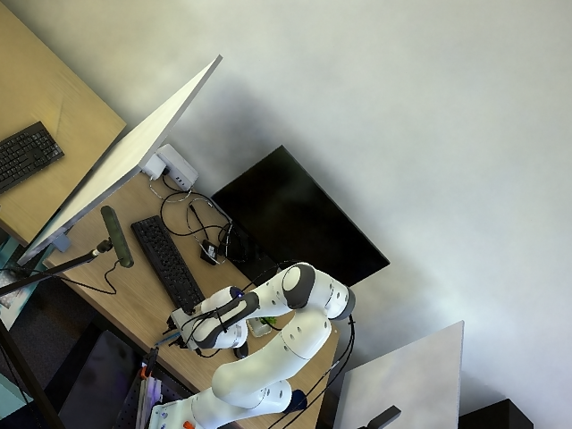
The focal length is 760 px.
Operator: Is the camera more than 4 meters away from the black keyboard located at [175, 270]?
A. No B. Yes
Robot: A
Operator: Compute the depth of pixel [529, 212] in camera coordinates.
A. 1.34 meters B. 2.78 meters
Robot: B
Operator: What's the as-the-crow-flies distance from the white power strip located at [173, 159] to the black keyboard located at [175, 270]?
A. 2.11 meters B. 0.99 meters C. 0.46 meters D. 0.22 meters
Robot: C
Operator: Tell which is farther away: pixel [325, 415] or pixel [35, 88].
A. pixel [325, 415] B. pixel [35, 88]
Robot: A
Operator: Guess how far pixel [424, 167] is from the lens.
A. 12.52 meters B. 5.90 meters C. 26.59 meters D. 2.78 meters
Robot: D
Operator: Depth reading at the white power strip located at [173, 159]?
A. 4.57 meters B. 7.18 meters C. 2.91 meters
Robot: C
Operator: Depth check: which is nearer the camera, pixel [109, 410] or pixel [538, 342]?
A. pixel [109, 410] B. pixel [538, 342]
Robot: A
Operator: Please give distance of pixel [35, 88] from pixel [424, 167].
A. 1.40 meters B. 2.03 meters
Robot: A
